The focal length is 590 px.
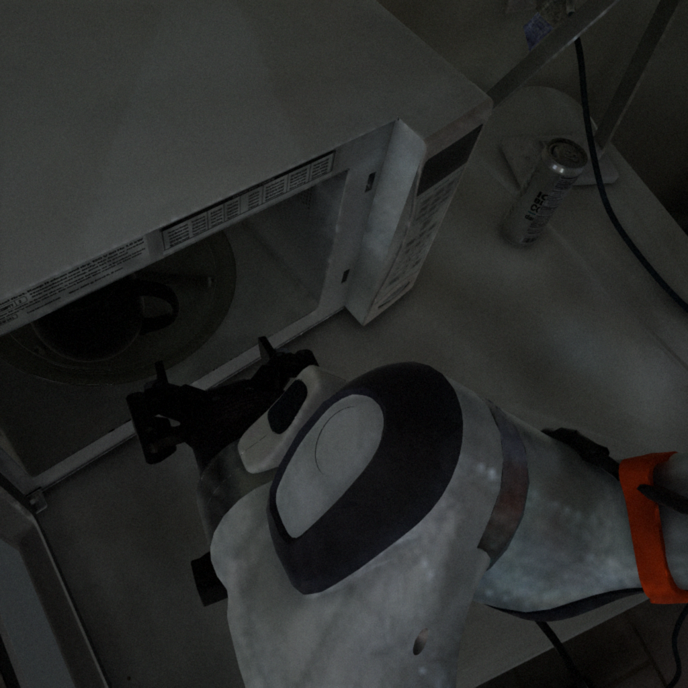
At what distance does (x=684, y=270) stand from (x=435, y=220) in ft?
1.598

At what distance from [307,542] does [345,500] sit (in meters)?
0.026

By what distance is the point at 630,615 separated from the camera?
1373 mm

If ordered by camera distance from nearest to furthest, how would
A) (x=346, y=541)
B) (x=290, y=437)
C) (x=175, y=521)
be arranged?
(x=346, y=541), (x=290, y=437), (x=175, y=521)

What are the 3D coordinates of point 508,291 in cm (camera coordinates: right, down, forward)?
(22.9, -7.2, 82.3)

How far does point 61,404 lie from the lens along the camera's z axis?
595 millimetres

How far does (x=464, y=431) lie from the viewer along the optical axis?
23.9 cm

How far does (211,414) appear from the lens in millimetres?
395

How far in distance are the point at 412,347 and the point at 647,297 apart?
0.373 meters

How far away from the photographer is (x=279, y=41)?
524 millimetres

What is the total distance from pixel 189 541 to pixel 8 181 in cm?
37.2

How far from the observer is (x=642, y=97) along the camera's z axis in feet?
4.305

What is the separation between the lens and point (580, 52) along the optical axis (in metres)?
0.820

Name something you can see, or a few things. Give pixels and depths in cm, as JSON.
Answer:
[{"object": "white desk lamp", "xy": [642, 63], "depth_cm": 81.8}, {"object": "silver can", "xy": [550, 169], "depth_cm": 74.8}, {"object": "black cable", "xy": [593, 158], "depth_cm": 84.8}]

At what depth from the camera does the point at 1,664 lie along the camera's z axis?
0.278m

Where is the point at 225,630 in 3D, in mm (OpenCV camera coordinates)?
(-112, 271, 562)

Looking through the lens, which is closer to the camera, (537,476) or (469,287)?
(537,476)

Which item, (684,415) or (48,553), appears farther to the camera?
(684,415)
